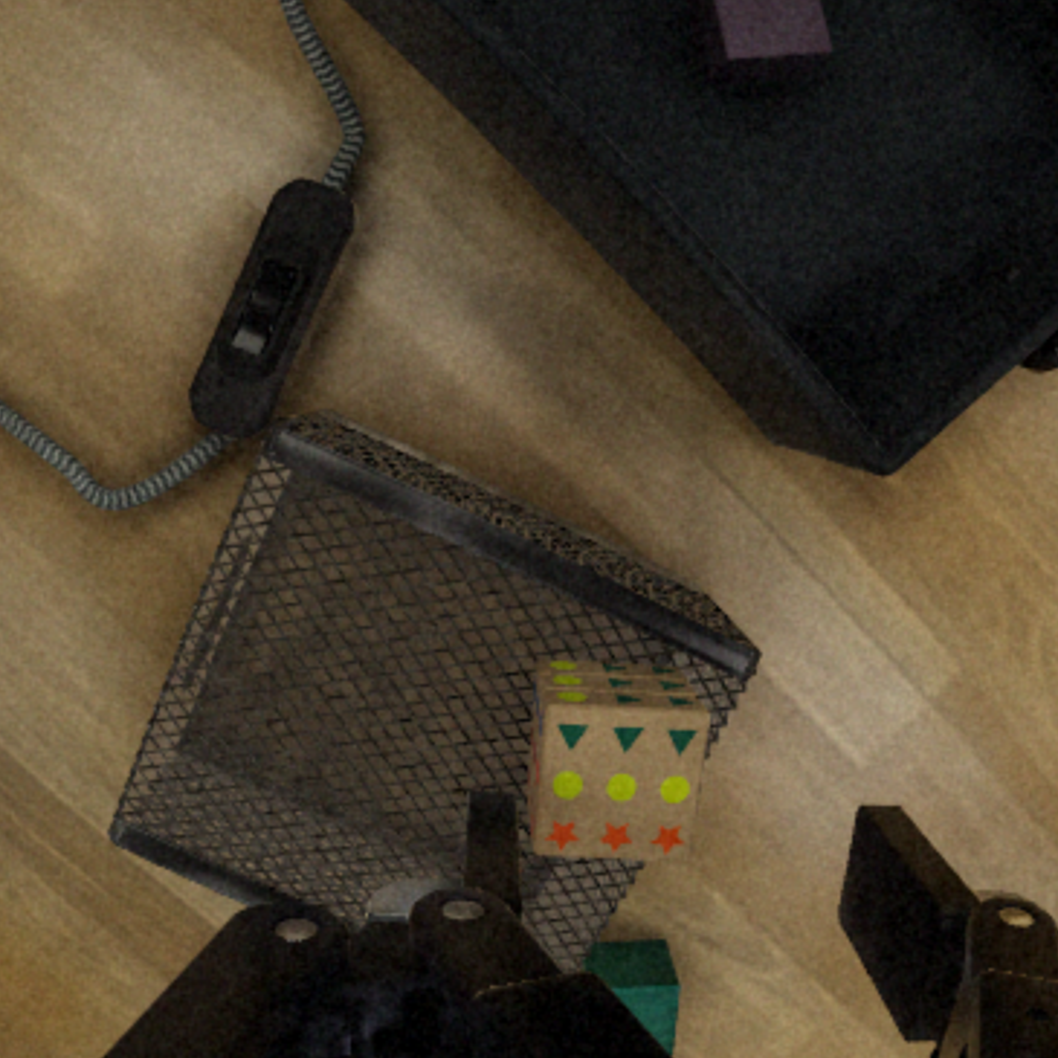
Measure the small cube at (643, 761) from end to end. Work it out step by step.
Real size ≈ 3.2 cm
Endpoints: (530, 756), (704, 765)
Apparent size = √((704 − 530)² + (765 − 756)²) = 174 px
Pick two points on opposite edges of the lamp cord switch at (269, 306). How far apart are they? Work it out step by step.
Real size ≈ 2.2 cm
Endpoints: (231, 290), (315, 327)
Apparent size = √((315 − 231)² + (327 − 290)²) = 92 px
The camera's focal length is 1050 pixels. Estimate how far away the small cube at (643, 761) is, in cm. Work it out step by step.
Distance from the camera = focal length × real size ÷ apparent size = 1050 × 3.2 ÷ 174 = 19.3 cm
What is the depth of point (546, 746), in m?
0.183
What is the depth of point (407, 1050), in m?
0.117
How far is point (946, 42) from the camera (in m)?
0.211
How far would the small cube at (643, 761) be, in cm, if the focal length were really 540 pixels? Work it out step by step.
Distance from the camera = focal length × real size ÷ apparent size = 540 × 3.2 ÷ 174 = 9.9 cm
